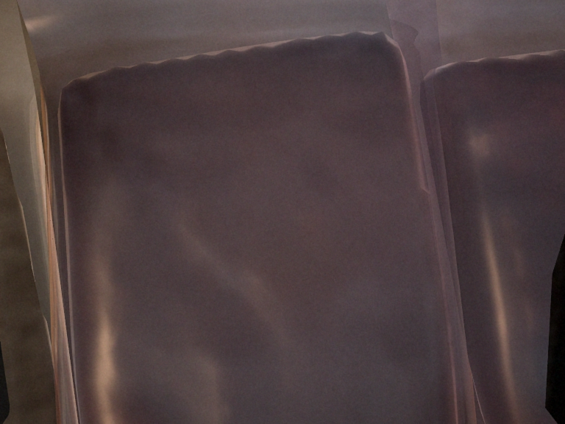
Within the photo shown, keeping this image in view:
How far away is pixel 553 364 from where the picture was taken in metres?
0.075

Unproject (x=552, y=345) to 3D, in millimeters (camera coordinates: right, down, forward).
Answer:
(34, 17, 75)

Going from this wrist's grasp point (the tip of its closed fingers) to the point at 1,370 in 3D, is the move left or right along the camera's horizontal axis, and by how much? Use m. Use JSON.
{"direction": "left", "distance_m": 0.034}

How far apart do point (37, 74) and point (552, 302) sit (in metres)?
0.109

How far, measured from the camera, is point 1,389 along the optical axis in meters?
0.074

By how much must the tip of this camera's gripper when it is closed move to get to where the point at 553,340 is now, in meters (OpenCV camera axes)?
(0.034, 0.002, 0.000)

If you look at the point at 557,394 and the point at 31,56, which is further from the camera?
the point at 31,56

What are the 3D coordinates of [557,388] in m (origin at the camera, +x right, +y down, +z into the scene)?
(0.034, 0.022, 0.074)

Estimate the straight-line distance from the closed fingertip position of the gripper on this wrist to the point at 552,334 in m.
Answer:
0.035

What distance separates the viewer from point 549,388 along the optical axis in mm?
76

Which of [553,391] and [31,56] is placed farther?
[31,56]

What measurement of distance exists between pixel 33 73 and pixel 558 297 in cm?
11.0

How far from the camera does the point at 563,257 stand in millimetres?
72

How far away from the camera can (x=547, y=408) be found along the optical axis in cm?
7.7

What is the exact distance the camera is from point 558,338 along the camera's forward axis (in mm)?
74

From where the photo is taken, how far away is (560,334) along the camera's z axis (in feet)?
0.240

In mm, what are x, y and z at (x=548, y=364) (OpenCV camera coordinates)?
(34, 19, 77)

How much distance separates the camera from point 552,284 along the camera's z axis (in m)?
0.078
